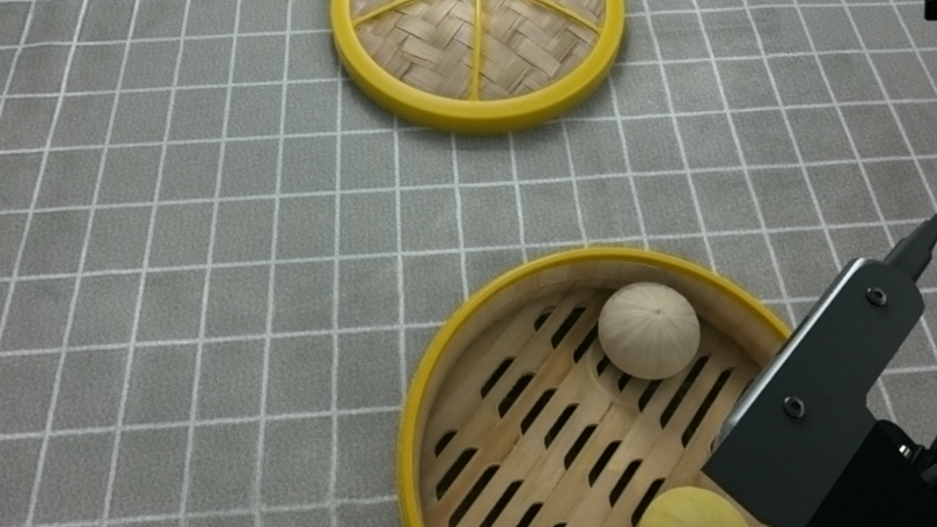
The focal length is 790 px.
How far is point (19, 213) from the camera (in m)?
0.507
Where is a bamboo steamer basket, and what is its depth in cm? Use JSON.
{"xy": [588, 511], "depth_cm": 39.3}
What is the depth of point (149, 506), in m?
0.415
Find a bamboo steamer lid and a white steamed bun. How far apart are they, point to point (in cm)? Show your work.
Bamboo steamer lid: pixel (473, 23), depth: about 55.5 cm
White steamed bun: pixel (649, 342), depth: about 40.5 cm
Difference in the image plane: about 20.9 cm
Depth difference = 55.5 - 40.5 = 15.0 cm
Total distance = sqrt(difference in the image plane^2 + depth difference^2) = sqrt(20.9^2 + 15.0^2) = 25.7 cm
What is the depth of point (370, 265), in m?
0.491
